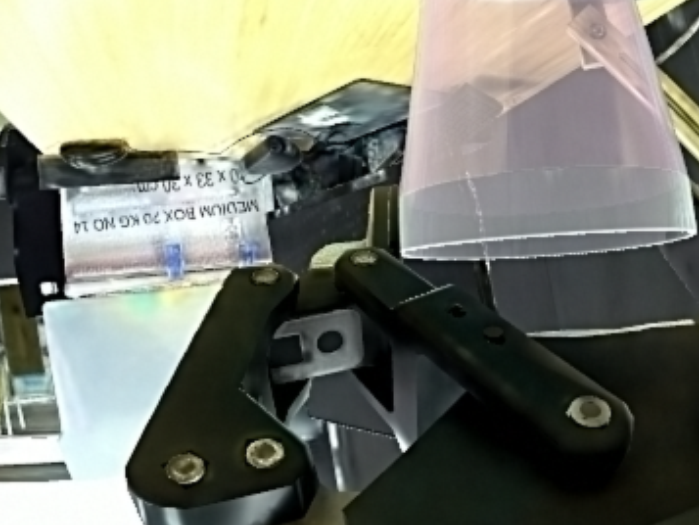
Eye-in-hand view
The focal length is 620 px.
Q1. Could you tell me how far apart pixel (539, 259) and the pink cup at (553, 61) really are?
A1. 1.275m.

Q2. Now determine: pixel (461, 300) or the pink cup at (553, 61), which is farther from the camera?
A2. The pink cup at (553, 61).

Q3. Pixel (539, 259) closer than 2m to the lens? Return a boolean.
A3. True

